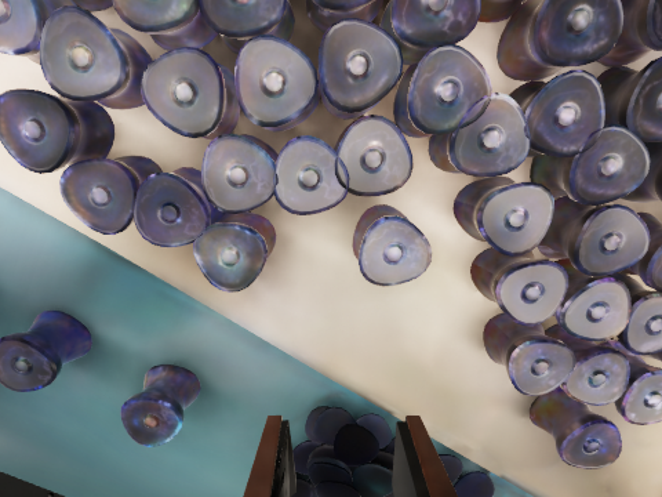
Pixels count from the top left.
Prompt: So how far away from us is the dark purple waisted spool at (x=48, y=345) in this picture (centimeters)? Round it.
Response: Roughly 12 centimeters from the viewpoint.

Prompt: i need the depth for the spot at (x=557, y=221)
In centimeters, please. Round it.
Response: I'd say 12 centimeters.

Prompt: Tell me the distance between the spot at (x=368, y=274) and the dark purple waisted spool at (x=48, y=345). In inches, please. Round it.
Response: They're about 5 inches apart.

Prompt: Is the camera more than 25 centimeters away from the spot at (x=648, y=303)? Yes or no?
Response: no

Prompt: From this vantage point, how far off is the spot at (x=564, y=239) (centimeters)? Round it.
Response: The spot at (x=564, y=239) sits about 12 centimeters away.

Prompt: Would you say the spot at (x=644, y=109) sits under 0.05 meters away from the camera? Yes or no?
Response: no

